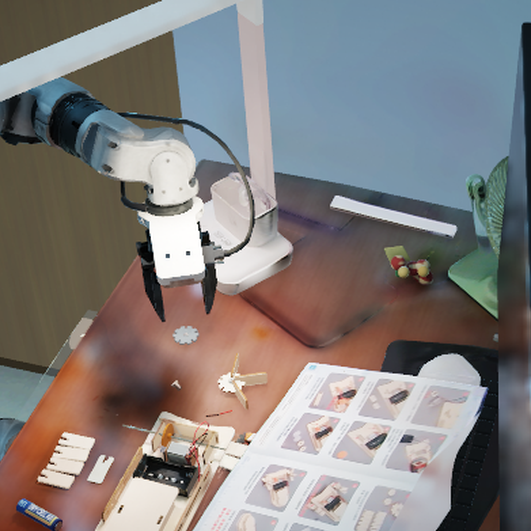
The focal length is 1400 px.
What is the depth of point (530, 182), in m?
1.080
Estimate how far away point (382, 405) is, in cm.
142.3
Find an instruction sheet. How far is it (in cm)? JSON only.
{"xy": [368, 439], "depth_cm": 139.1}
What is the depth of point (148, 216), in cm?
143.5
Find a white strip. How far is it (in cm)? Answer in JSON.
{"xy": [387, 216], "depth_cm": 167.8}
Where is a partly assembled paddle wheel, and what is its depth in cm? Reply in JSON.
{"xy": [230, 379], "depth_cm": 148.0}
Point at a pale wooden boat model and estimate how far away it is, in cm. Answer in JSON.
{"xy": [151, 515], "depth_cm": 133.7}
